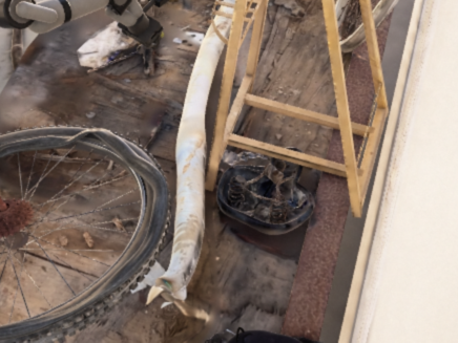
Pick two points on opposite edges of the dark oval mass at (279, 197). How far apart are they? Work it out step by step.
Real size: about 21.9 cm
Endpoints: (218, 182), (314, 206)
Apparent size = sqrt((314 - 218)^2 + (206 - 182)^2) = 99 px
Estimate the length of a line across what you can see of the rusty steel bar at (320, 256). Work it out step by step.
Real size: about 7.6 cm
Endpoints: (301, 252), (337, 261)
Apparent size = sqrt((337 - 301)^2 + (261 - 252)^2) = 37 px
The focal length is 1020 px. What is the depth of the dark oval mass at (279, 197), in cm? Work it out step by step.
Distance = focal length * real size / apparent size = 1020 * 21.9 / 99 = 225.6 cm
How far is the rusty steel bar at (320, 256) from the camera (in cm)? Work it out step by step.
Distance = focal length * real size / apparent size = 1020 * 7.6 / 37 = 209.5 cm
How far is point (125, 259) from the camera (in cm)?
194.5
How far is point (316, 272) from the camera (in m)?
2.139
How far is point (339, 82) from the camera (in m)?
2.053
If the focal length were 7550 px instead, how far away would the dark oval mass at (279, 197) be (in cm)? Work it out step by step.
Distance = focal length * real size / apparent size = 7550 * 21.9 / 99 = 1670.2 cm
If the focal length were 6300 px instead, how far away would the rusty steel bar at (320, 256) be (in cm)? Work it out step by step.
Distance = focal length * real size / apparent size = 6300 * 7.6 / 37 = 1294.1 cm
